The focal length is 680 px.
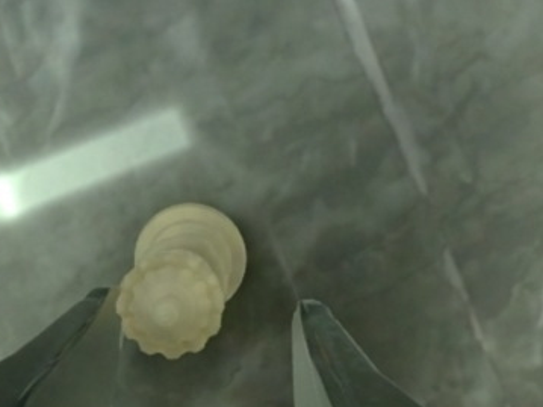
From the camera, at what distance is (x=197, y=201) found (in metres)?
0.155

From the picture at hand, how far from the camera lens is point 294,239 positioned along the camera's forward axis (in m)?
0.157

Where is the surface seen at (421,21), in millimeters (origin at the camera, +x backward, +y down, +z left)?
(-156, -42, -34)

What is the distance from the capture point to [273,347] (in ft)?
0.520

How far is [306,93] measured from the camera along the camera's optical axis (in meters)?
0.155

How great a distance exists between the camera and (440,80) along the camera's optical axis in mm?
157

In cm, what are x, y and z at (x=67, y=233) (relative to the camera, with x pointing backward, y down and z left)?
(-15.4, 0.7, 4.7)

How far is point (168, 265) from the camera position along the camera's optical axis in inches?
4.07

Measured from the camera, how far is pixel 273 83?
0.155 m

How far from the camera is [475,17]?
0.513 ft

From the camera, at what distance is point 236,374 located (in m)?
0.158
